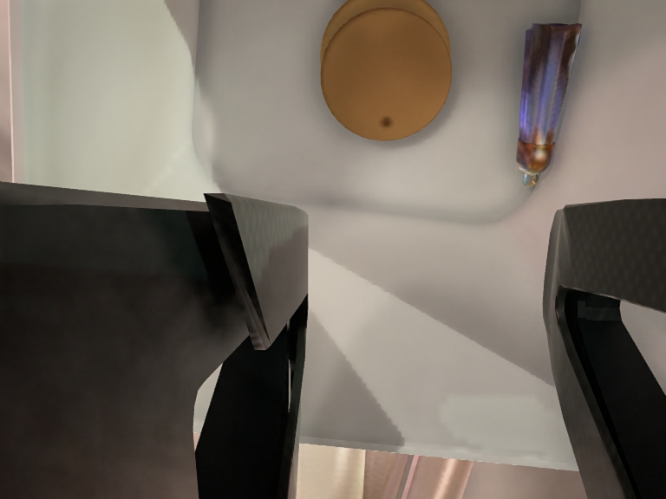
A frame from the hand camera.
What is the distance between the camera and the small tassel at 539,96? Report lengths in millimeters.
152 mm
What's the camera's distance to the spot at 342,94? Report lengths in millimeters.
154 mm
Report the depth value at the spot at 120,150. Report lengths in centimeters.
11.7 cm
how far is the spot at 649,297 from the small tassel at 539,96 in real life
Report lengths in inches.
3.9 in
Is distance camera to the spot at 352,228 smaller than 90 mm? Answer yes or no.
No
